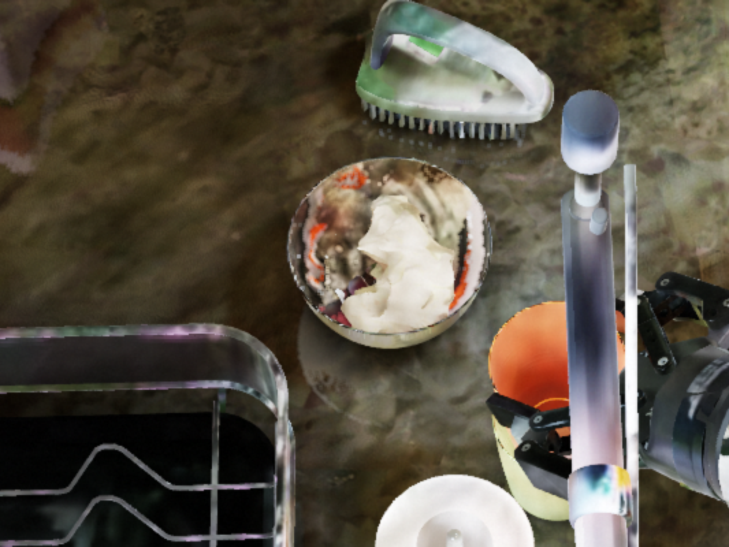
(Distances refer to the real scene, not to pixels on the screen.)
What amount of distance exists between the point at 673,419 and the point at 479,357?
0.301 meters

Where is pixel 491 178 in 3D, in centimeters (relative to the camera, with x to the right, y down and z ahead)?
(7.9, -5.9, 206.7)

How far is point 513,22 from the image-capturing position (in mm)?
2123

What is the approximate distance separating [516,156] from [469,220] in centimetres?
8.5

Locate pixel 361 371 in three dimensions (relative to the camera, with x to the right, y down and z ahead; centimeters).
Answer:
(-0.2, 5.9, 200.5)

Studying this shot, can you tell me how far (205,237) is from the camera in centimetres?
205.3

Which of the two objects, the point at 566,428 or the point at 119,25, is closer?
the point at 566,428

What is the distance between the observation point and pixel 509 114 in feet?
6.749

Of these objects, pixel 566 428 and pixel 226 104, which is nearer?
pixel 566 428

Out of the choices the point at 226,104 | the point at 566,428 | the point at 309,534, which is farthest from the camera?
the point at 226,104

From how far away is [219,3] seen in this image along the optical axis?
213.7cm

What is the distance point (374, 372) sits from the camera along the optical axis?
6.576 ft

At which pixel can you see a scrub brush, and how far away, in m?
[439,59], 2.076 m

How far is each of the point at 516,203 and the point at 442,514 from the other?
17.33 inches

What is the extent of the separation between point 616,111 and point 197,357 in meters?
0.381

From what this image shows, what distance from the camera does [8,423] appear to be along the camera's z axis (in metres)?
1.960

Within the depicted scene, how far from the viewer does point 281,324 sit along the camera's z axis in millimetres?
2022

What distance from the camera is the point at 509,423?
1821 mm
